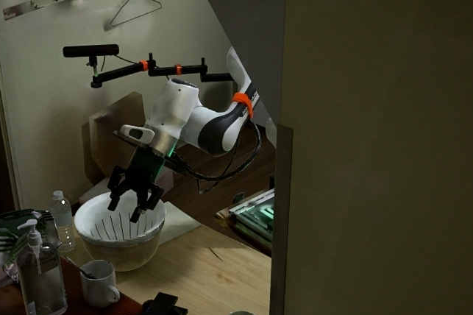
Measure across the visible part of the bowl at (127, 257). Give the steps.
Actual size ≈ 21.0 cm
Edges: (86, 252), (159, 243)
Size in pixels = sqrt((159 - 86)^2 + (252 - 243)^2) = 74 px
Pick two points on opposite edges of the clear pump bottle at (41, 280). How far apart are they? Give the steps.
Actual size ≈ 9.7 cm
Edges: (20, 285), (62, 277)
Size in pixels = sqrt((62 - 20)^2 + (285 - 277)^2) = 43 px
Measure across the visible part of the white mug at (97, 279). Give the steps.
Actual size ≈ 11.8 cm
Edges: (94, 260), (103, 307)
Size in pixels = sqrt((103 - 94)^2 + (307 - 260)^2) = 48 px
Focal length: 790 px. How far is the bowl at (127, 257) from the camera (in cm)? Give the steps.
Depth = focal length * actual size / size in pixels = 790 * 21.0 / 74 = 224.2 cm
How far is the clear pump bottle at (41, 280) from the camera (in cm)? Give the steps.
Depth = focal length * actual size / size in pixels = 790 * 9.7 / 43 = 178.2 cm
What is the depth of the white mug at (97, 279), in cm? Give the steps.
Depth = focal length * actual size / size in pixels = 790 * 11.8 / 48 = 194.2 cm
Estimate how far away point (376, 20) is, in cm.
95.4
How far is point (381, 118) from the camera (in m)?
1.010
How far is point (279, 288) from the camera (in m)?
1.279
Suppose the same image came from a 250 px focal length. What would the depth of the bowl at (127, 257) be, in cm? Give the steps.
Depth = focal length * actual size / size in pixels = 250 * 21.0 / 74 = 70.9 cm
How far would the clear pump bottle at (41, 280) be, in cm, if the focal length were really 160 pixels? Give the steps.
Depth = focal length * actual size / size in pixels = 160 * 9.7 / 43 = 36.1 cm
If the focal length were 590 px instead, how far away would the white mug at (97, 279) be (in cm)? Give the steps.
Depth = focal length * actual size / size in pixels = 590 * 11.8 / 48 = 145.0 cm
